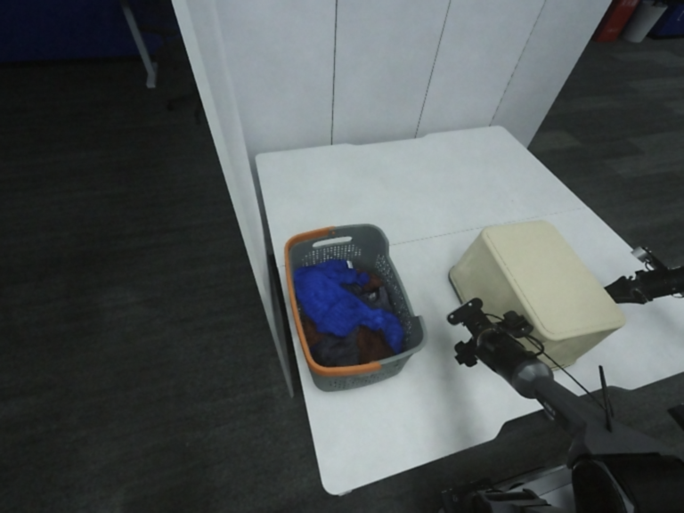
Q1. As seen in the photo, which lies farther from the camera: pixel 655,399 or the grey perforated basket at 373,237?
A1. My answer is pixel 655,399.

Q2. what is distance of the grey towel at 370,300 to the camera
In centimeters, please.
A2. Somewhere near 86.2 cm.

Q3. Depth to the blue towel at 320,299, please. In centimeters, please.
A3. Approximately 83.6 cm.

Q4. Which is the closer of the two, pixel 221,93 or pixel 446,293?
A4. Pixel 221,93 sits closer.

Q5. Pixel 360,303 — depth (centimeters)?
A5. About 84.2 cm from the camera.

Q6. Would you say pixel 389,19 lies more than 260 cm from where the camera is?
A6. No.

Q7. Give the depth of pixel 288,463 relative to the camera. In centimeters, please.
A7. I'd say 131.2 cm.

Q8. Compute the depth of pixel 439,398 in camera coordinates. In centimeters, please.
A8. That's 78.4 cm.

